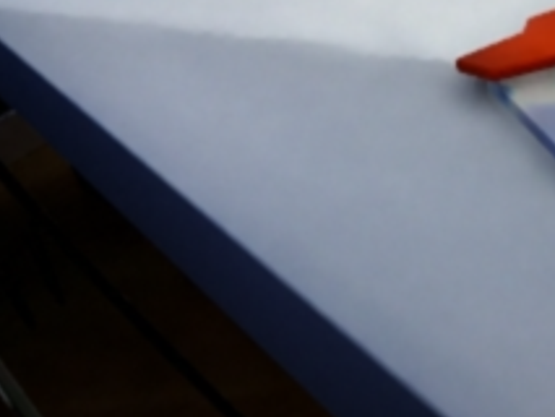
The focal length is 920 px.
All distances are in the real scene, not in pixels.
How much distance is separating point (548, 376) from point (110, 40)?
14.7cm

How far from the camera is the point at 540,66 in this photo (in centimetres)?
18.1

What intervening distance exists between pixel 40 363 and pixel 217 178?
105.1cm

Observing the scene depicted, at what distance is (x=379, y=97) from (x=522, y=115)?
32mm

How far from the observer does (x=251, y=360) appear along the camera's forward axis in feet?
3.66

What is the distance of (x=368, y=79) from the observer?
0.20m

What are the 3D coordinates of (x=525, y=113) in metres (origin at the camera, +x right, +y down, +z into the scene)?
(0.048, -0.018, 0.175)

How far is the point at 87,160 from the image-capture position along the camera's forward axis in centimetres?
23.3

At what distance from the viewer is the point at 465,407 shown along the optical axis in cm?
13.3

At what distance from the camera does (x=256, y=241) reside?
0.17m

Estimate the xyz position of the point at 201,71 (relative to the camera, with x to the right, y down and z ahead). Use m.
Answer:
(-0.018, -0.032, 0.216)

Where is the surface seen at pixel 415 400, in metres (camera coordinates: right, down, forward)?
(0.020, 0.028, 0.137)

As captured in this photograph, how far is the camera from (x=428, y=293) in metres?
0.15

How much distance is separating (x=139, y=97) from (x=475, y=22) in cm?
8.0

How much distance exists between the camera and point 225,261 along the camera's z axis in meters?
0.18

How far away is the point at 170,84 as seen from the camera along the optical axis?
0.702 feet

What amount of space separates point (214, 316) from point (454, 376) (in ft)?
3.46
